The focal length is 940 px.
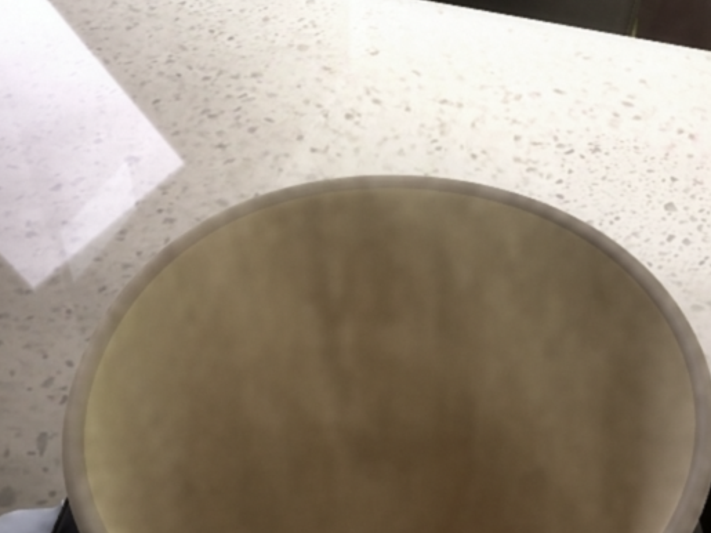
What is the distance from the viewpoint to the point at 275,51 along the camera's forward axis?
0.396 m

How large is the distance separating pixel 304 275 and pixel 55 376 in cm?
13.1

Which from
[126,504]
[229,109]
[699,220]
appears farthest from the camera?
[229,109]

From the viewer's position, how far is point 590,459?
0.167 metres

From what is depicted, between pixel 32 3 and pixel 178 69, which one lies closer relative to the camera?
pixel 178 69

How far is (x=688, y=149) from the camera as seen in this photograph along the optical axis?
1.143 feet

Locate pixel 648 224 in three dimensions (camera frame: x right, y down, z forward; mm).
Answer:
(100, -14, 319)

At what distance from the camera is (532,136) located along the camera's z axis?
35.5cm

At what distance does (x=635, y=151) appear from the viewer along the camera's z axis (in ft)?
1.141

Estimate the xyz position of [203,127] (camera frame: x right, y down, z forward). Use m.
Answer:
(-0.057, -0.053, 0.358)

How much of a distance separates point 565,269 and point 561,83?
24.1cm

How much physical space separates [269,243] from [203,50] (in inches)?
9.96

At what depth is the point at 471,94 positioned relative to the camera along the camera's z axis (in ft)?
1.227

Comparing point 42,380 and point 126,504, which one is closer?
point 126,504

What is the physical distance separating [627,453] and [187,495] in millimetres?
76

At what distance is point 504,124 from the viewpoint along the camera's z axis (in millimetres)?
360

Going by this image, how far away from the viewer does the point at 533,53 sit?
39.6 centimetres

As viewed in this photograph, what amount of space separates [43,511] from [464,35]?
1.028 ft

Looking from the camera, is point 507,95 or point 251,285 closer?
point 251,285

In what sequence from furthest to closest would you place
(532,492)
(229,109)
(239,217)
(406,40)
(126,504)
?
(406,40), (229,109), (532,492), (239,217), (126,504)

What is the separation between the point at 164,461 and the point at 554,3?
3.734 feet

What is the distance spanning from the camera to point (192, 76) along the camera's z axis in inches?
15.06

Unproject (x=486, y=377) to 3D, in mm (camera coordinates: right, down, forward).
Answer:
(25, 22, 182)
